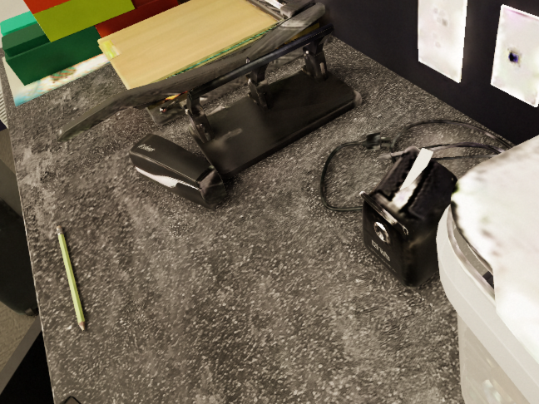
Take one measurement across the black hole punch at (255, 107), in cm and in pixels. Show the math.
Physical size ≈ 24.7 cm
Edge pixels: (195, 142), (326, 68)
Size in the image = √((326 - 195)² + (142 - 68)²) = 150 px
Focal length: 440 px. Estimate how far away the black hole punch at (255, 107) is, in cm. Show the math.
Distance from the camera = focal length · physical size / size in the image = 440 · 24.7 / 150 = 72.5 cm
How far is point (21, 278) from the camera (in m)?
1.46
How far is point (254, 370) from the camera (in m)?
0.44
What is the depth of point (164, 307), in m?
0.51
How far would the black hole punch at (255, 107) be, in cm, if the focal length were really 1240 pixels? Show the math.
Distance from the camera = focal length · physical size / size in the image = 1240 · 24.7 / 150 = 204.2 cm
